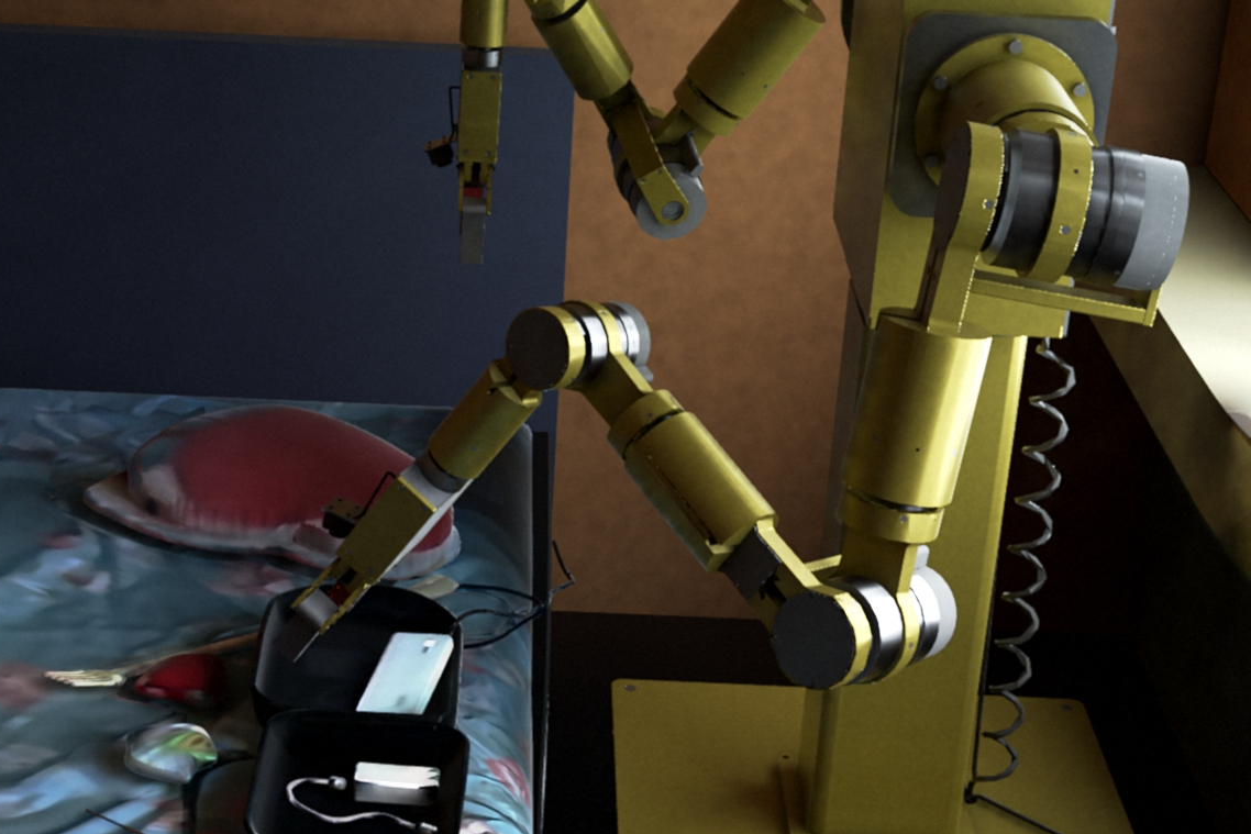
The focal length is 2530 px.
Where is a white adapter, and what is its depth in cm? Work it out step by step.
Pixel: (383, 790)
Opposite edges: (354, 781), (438, 787)
Apparent size = √((438 - 354)² + (787 - 781)²) = 84 px
Actual size ≈ 7.4 cm
Depth = focal length × actual size / apparent size = 2530 × 7.4 / 84 = 222.9 cm
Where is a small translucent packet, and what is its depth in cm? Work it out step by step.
Pixel: (155, 760)
Opposite edges: (125, 753), (216, 753)
Apparent size = 216 - 125 = 91 px
Actual size ≈ 8.2 cm
Depth = focal length × actual size / apparent size = 2530 × 8.2 / 91 = 228.0 cm
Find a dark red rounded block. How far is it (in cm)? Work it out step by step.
Pixel: (170, 681)
Opposite edges: (148, 669), (226, 685)
Apparent size = √((226 - 148)² + (685 - 669)²) = 80 px
Actual size ≈ 7.8 cm
Depth = focal length × actual size / apparent size = 2530 × 7.8 / 80 = 246.7 cm
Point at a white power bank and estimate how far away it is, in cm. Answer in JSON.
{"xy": [399, 675], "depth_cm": 240.6}
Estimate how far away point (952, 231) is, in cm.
174.4
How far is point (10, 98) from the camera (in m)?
3.057
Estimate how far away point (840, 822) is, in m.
2.378
